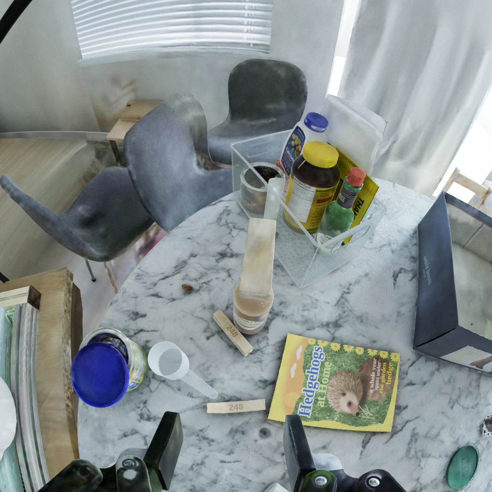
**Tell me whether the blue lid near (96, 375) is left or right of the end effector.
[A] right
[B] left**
B

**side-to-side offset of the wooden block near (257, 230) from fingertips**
1.8 cm to the right.

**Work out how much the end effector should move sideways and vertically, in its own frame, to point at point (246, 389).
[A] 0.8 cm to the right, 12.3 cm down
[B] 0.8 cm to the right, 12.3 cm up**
A

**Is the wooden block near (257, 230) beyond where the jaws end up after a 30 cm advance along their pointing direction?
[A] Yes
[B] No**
B

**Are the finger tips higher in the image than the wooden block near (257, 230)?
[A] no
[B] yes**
A

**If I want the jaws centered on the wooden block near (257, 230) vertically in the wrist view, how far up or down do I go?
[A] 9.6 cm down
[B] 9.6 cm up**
B

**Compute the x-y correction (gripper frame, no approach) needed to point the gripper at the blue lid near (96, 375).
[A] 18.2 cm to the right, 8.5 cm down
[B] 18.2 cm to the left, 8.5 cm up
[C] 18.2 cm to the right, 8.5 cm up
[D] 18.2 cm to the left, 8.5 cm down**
D

